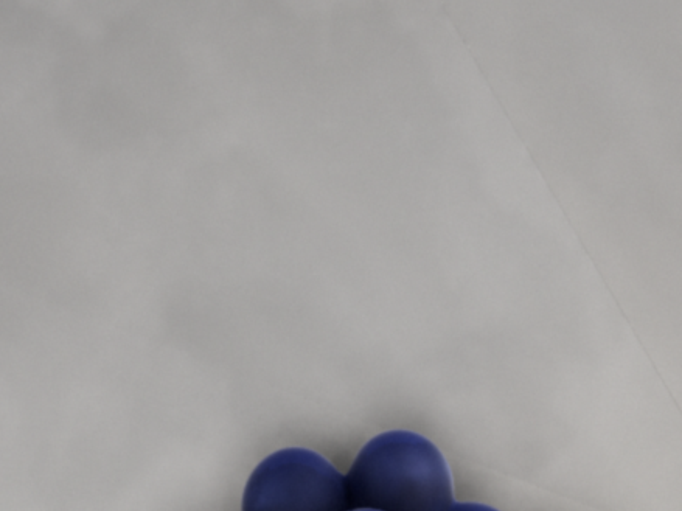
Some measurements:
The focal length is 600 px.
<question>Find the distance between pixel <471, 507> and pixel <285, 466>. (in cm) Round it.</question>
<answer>3 centimetres</answer>
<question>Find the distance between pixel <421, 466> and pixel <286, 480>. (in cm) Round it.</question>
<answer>2 centimetres</answer>
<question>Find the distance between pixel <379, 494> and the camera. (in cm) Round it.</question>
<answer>9 centimetres</answer>
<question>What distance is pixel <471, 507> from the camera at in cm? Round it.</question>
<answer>10 centimetres</answer>
